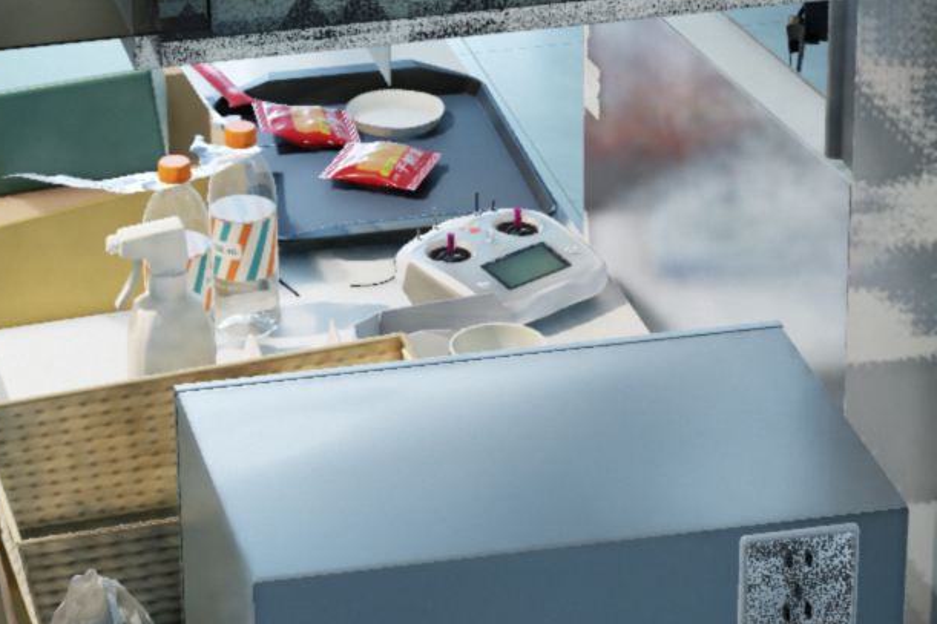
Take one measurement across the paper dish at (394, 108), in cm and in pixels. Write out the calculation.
Actual span ~ 10.1 cm
Edge pixels: (346, 113), (442, 113)
Apparent span = 442 - 346 = 96 px
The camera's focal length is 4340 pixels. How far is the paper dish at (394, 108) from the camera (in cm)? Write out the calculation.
Depth = focal length * actual span / apparent span = 4340 * 10.1 / 96 = 456.6 cm
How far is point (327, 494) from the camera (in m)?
3.238
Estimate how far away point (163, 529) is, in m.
3.525
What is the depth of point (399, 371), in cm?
341.9
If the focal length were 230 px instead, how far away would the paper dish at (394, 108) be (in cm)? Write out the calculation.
Depth = focal length * actual span / apparent span = 230 * 10.1 / 96 = 24.2 cm
